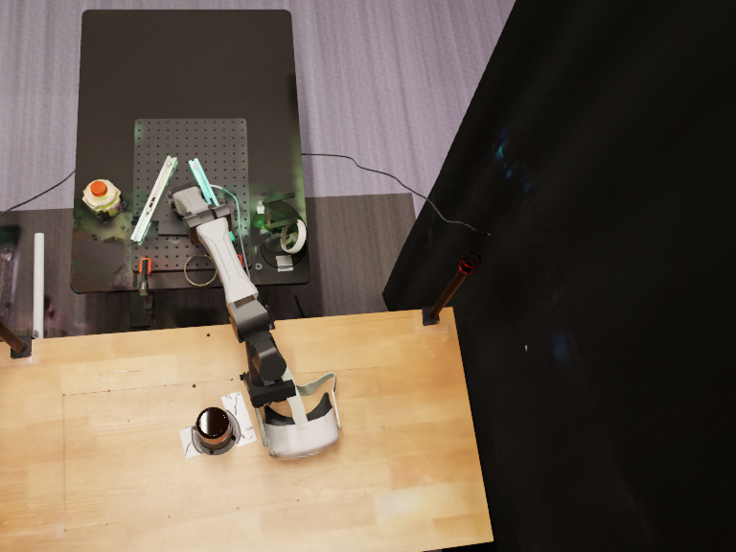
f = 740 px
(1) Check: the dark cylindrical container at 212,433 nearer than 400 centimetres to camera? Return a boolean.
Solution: true
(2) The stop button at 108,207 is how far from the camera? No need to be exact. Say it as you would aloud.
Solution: one hundred eighty-nine centimetres
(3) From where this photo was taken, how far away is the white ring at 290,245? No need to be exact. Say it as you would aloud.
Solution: one hundred ninety centimetres
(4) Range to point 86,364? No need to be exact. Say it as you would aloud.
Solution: one hundred seventy-seven centimetres
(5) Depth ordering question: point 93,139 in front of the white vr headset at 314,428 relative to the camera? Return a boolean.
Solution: false
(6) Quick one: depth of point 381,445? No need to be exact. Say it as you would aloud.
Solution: one hundred eighty centimetres
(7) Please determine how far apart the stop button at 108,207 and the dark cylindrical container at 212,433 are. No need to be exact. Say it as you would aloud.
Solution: sixty-seven centimetres
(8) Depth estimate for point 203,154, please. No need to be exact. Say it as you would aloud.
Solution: two hundred three centimetres
